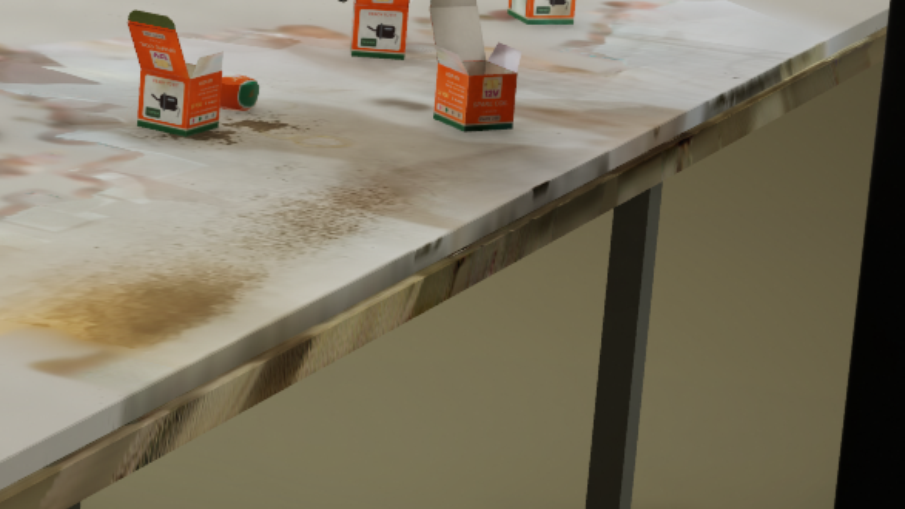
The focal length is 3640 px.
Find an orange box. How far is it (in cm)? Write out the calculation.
Position in the image: (477, 79)
Endpoints: (437, 62), (519, 59)
Apparent span = sqrt((519 - 437)^2 + (62 - 59)^2) = 82 px
Real span: about 6.7 cm
Distance from the camera = focal length * real span / apparent span = 3640 * 6.7 / 82 = 297.4 cm
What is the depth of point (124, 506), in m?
4.64
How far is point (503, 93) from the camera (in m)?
3.00
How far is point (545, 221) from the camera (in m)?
2.82
